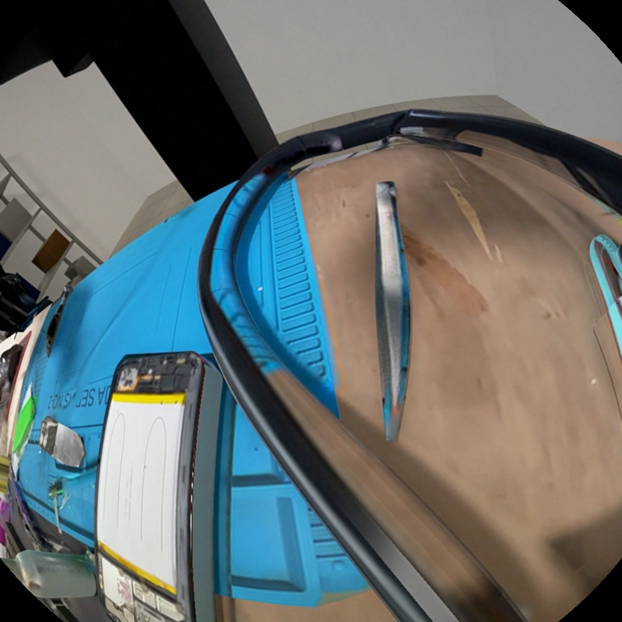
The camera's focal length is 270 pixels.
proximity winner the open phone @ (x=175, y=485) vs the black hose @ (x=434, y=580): The black hose
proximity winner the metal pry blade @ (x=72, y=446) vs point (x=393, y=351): Point (x=393, y=351)
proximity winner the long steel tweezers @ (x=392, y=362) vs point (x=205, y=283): The long steel tweezers @ (x=392, y=362)
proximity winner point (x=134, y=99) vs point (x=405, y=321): Point (x=405, y=321)
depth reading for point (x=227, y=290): 4.9 inches
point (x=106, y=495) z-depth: 3.6 inches
